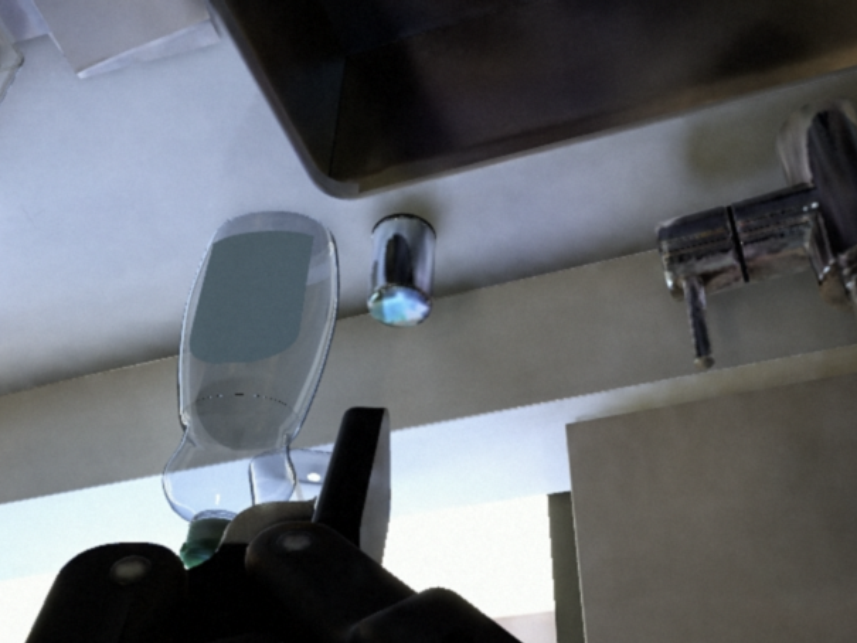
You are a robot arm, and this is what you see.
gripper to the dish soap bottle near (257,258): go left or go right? left
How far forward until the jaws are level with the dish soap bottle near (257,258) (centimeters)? 36.4
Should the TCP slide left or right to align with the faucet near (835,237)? right
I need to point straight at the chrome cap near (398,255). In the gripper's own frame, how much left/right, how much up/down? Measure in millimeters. left: 71, down: 76
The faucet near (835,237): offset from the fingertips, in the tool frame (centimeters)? right: 14.6, down: 4.0, forward: 28.9
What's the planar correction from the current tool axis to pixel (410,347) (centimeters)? left: 6.7, down: 14.8
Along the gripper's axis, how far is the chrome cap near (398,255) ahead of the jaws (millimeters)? 373
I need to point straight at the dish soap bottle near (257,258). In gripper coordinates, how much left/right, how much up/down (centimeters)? left: 15.2, down: 7.6
